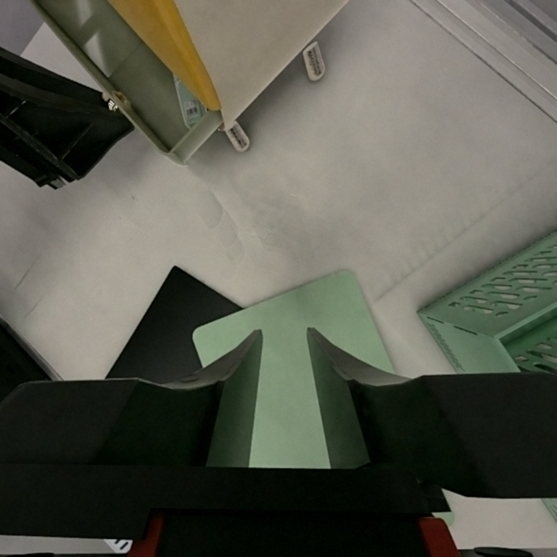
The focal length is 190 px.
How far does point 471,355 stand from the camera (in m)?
0.18

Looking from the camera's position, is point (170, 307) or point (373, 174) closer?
point (373, 174)

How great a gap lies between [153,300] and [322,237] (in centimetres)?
23.6

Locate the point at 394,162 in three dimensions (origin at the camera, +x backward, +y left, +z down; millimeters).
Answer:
(-232, -138, -139)

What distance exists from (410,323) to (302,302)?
0.13m

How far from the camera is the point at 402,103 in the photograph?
0.753 feet

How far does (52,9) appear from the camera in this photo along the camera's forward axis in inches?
7.31

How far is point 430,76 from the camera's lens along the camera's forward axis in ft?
0.74

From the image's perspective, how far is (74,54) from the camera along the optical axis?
0.16 meters

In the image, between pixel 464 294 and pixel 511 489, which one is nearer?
pixel 511 489

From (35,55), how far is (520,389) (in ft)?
1.81

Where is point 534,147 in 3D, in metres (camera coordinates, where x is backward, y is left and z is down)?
(-0.218, -0.289, -0.147)

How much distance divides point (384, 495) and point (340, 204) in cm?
25.5

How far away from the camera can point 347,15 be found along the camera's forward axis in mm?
233

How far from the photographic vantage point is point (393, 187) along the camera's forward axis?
0.23m

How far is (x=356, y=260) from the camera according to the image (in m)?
0.24

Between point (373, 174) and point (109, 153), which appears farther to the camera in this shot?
point (109, 153)
